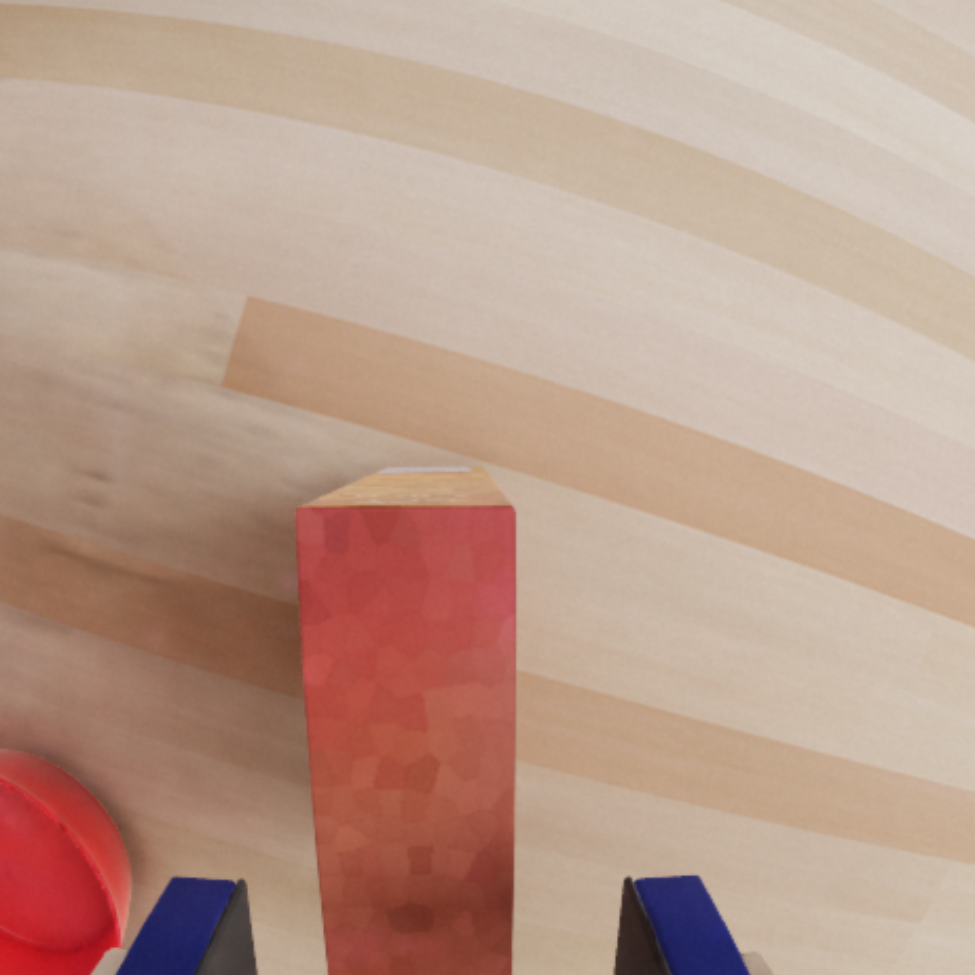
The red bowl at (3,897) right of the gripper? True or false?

False.

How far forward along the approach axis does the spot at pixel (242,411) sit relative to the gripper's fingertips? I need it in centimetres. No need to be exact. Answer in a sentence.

The gripper's remaining advance to be level with the spot at pixel (242,411) is 18 centimetres.

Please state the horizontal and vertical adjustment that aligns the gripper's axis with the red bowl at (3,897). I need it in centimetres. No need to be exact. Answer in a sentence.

The alignment correction needed for the red bowl at (3,897) in the tool frame is 19 centimetres to the left and 12 centimetres down.

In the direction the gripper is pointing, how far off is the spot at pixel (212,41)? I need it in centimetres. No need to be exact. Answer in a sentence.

The forward distance from the fingertips along the approach axis to the spot at pixel (212,41) is 18 centimetres.

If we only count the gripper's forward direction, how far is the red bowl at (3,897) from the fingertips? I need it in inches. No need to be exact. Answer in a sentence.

The fingertips would draw level with the red bowl at (3,897) after a forward move of 7 inches.

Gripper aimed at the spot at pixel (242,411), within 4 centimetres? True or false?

False.

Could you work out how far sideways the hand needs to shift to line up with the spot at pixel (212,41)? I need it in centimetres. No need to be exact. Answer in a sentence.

Relative to the jaws, the side-to-side position of the spot at pixel (212,41) is 9 centimetres to the left.

